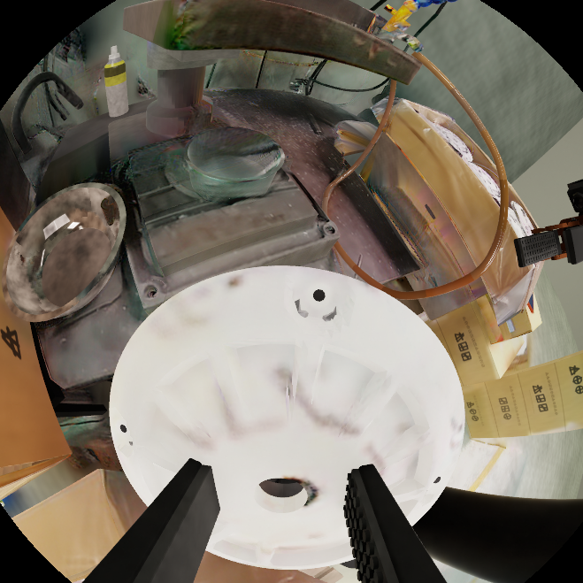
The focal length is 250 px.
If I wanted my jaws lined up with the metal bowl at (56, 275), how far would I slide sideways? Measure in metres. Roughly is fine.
About 0.36 m to the left, I think.

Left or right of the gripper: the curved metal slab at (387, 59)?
Should be right.

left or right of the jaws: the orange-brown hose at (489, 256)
Right, that's it.

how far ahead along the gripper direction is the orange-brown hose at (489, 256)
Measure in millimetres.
The orange-brown hose at (489, 256): 135 mm.

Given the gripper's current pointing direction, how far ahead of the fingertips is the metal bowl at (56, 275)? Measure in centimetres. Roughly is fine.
The metal bowl at (56, 275): 17 cm.

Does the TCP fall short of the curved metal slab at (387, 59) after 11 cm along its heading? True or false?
False

